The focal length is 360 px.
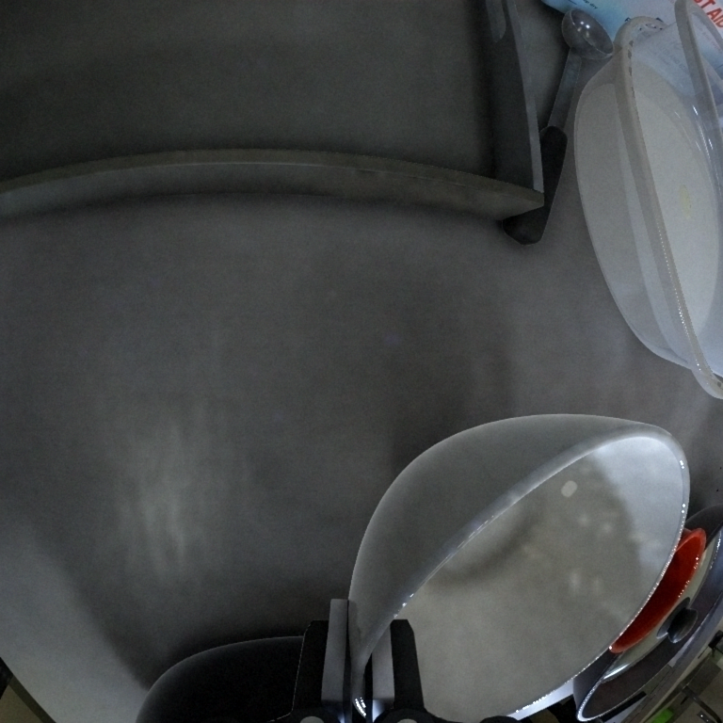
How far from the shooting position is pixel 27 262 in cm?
11.5

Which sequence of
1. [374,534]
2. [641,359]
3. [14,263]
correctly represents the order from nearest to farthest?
[374,534] < [14,263] < [641,359]

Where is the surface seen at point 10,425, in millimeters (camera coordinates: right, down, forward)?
(-179, 33, 122)

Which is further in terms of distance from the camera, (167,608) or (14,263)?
(167,608)

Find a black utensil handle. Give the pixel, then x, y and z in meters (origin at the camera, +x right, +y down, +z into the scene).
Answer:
(523, 227), at (0.074, -0.061, 0.148)

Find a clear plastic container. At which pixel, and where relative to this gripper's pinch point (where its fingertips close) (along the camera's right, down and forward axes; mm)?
(661, 323), offset (159, -98, 54)

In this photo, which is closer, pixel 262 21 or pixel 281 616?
pixel 262 21

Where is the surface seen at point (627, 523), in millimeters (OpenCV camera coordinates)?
(111, 68, 113)

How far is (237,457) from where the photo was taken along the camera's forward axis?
0.150 meters

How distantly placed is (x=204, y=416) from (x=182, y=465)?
0.027m

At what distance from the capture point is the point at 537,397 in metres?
0.178

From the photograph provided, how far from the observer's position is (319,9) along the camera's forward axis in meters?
0.121

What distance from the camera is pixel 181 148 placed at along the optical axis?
122mm

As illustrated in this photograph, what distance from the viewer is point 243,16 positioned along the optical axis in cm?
11.4

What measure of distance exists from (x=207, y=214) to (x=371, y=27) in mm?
126

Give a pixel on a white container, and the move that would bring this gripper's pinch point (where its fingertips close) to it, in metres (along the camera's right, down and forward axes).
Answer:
(468,565), offset (0.052, 0.021, 0.060)

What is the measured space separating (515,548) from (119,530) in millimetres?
200

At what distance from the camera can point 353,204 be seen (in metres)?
0.145

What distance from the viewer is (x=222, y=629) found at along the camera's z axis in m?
0.161

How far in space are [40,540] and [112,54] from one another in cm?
26.3
